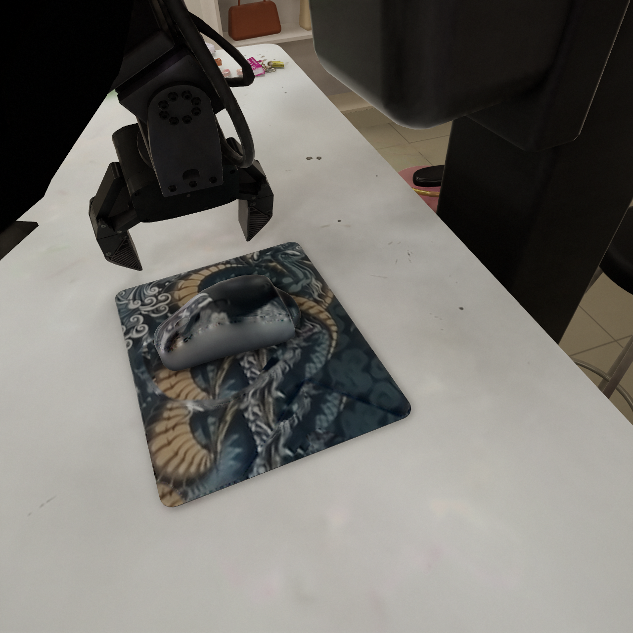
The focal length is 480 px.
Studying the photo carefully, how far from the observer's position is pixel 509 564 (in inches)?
11.24

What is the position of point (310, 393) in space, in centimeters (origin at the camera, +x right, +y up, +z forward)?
(-0.5, -5.9, 37.1)

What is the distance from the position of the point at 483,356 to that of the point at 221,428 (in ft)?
0.706

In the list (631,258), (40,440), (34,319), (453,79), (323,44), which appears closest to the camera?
(453,79)

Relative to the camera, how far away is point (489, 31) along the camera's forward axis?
12.41 inches

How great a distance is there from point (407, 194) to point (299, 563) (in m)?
0.416

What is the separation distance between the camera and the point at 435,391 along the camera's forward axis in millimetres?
371

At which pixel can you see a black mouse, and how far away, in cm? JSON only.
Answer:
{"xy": [226, 319], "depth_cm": 38.1}

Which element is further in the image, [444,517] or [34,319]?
[34,319]

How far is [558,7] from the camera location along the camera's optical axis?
0.326m

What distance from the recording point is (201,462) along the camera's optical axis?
1.095 ft

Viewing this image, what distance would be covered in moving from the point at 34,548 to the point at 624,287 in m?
0.982

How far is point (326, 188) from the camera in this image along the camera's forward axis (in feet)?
1.896

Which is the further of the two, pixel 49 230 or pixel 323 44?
pixel 49 230

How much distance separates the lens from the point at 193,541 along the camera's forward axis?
0.300 m

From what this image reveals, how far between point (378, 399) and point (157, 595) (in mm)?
191

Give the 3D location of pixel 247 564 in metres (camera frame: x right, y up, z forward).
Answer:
(-0.042, -0.149, 0.290)

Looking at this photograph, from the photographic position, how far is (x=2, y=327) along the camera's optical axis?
0.434 metres
